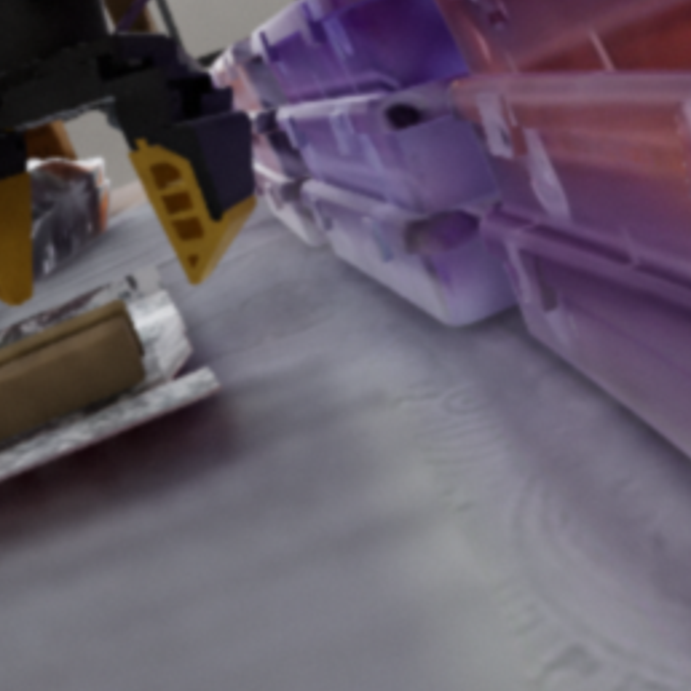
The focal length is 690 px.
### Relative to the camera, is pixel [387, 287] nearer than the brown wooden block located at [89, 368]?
No

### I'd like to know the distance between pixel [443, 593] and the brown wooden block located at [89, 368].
18.0 cm

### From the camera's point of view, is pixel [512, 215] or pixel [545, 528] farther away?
Pixel [512, 215]

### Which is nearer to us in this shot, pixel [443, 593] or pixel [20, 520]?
Pixel [443, 593]

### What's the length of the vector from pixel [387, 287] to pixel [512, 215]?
10.6 cm

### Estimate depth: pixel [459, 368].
21.3 cm

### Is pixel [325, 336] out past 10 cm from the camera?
Yes

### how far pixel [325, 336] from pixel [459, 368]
7.1 cm

